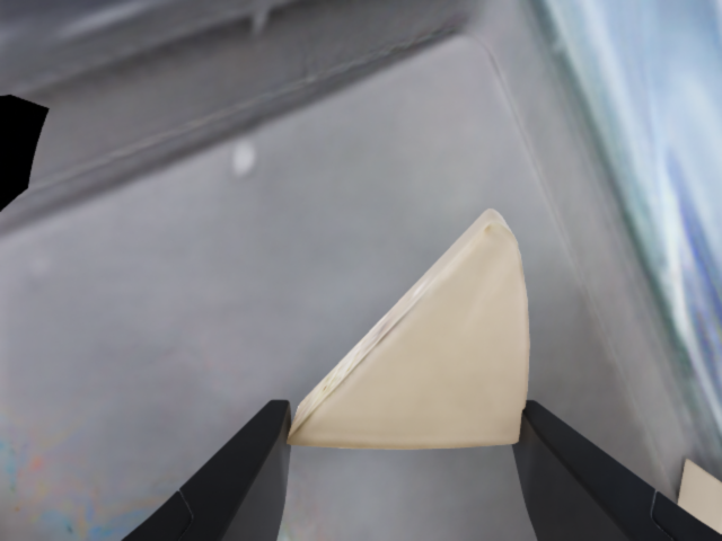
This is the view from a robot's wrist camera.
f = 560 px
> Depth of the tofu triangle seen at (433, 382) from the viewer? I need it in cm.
11.0 centimeters
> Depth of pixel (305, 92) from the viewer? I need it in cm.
15.9 centimeters
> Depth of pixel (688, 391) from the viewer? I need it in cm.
20.5 centimeters
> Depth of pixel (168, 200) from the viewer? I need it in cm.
14.6 centimeters
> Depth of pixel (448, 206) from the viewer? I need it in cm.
17.4 centimeters
